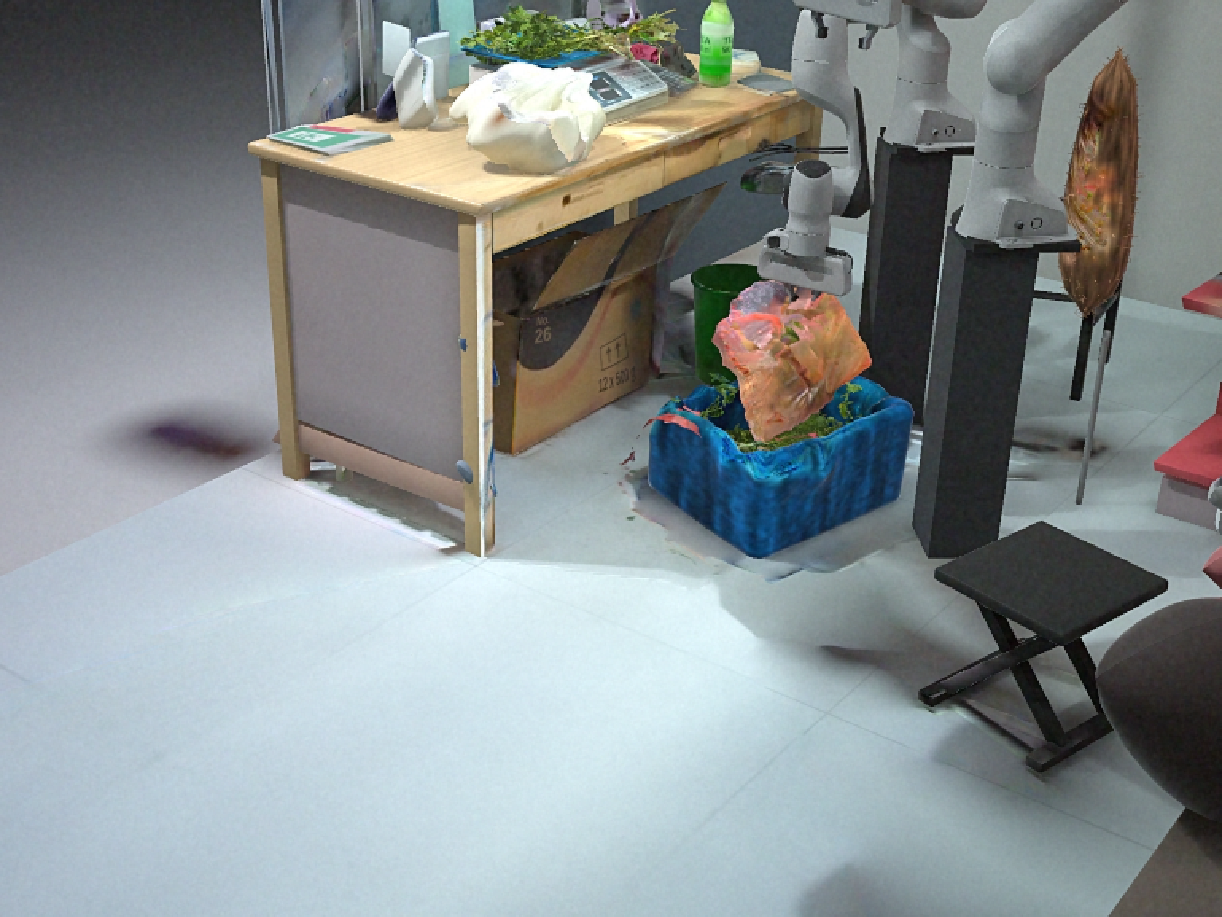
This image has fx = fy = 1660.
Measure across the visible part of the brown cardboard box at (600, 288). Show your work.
True span ≈ 42.8 cm
Endpoints: (578, 230), (638, 388)
Span in the image = √((638 − 578)² + (388 − 230)²) = 169 px
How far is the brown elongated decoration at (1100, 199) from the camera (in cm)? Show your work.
True span ≈ 50.9 cm
Endpoints: (1091, 311), (1113, 57)
Span in the image = √((1113 − 1091)² + (311 − 57)²) = 255 px
Depth = focal length × true span / span in the image = 1660 × 50.9 / 255 = 331.3 cm
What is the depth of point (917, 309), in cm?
382.3
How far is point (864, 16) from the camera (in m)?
2.79
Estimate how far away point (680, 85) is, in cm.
376.2
